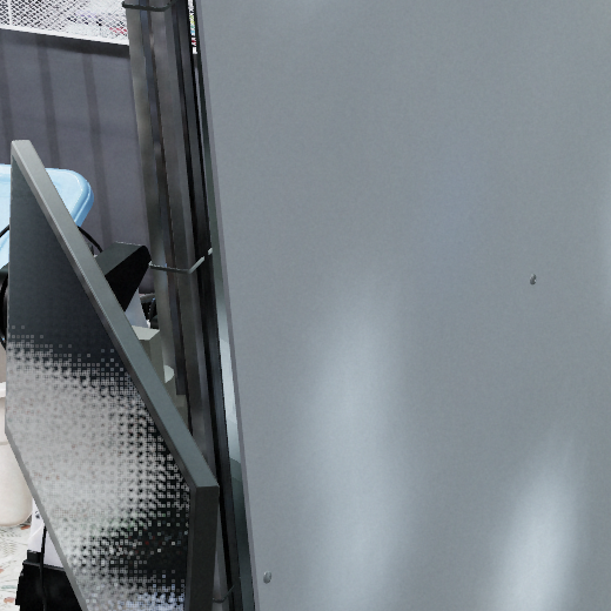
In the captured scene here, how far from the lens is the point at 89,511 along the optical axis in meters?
2.047

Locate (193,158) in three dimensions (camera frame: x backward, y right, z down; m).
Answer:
(-2.109, -0.075, -0.099)

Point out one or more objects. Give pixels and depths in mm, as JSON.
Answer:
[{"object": "white mesh basket", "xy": [72, 28], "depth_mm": 3269}]

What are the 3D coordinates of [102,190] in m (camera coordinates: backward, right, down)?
(-3.511, -0.227, -0.128)

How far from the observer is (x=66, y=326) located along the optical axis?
6.833 feet

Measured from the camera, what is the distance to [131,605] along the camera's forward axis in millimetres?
1948

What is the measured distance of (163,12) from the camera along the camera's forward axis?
2.043 m

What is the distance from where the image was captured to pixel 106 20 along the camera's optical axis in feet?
10.680

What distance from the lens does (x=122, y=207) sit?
3.508 metres

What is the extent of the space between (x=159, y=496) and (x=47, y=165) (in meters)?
1.706

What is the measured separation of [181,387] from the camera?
218.5cm

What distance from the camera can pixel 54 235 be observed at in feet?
6.895
